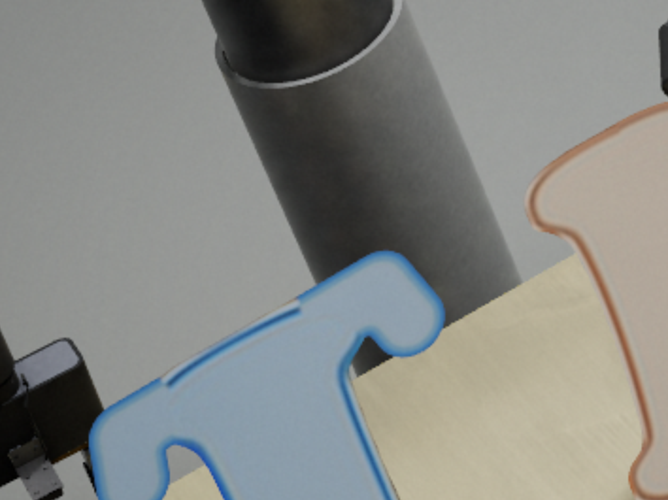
**Determine whether the spot at (389,93) is positioned at a distance of less than 10 feet from the camera.**
no

**What distance separates the spot at (66,370) from the spot at (334,134)? Round it. Spell it out.**
two feet

**Depth reading at the spot at (319,106)? Round it. Spell it out.**
fifteen feet

**Estimate the distance between the camera and the spot at (66,370). Round it. Spell it out.**
fourteen feet

**What's the depth of the spot at (342,187) in this frame? Round it. Spell it out.**
sixteen feet

**What is the distance between the camera and the spot at (334,134)? Round it. Spell it out.**
sixteen feet

